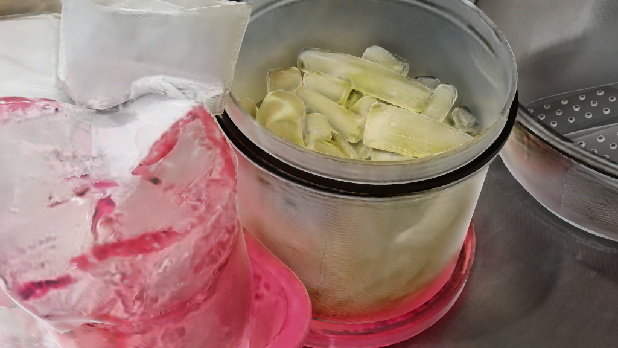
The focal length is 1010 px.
How far from point 52,30 is point 557,185? Use metres. Reply in plain English.
Somewhere around 0.229 metres.
How far from point 262,184 is point 200,294? Use metres. Reply in plain English.
Somewhere around 0.067 metres.
How far from point 214,153 is point 347,148? Use metres. Reply in plain English.
Somewhere around 0.098 metres.
From where this photo was taken, how far away is point 262,184? Use metres. Reply in plain English.
About 0.396 metres.
When you look at this photo, can you tell me which of the two, point 347,148 or point 214,153, is positioned farther away from the camera that took it? Reply in plain English.
I think point 347,148.
